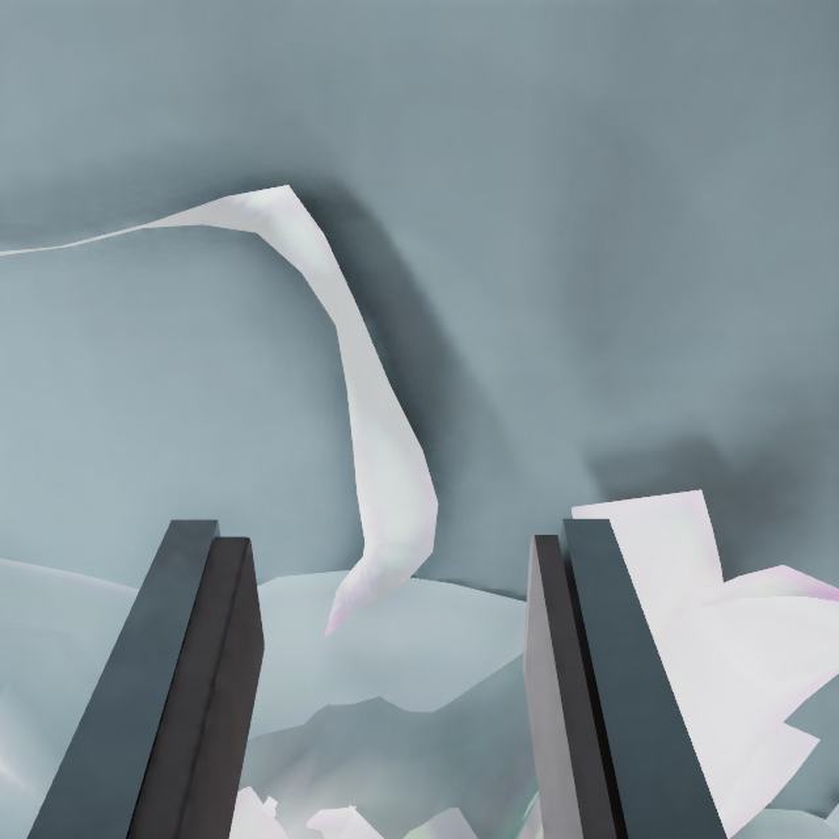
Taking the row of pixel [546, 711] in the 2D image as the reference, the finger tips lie above it.
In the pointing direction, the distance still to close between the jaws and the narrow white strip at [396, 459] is 1.7 cm.
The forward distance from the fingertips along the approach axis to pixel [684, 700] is 1.0 cm.
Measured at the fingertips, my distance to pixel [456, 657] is 4.5 cm.
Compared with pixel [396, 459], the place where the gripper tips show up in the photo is lower.
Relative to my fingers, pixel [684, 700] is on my right.
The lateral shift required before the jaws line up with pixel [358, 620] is 0.6 cm to the left.
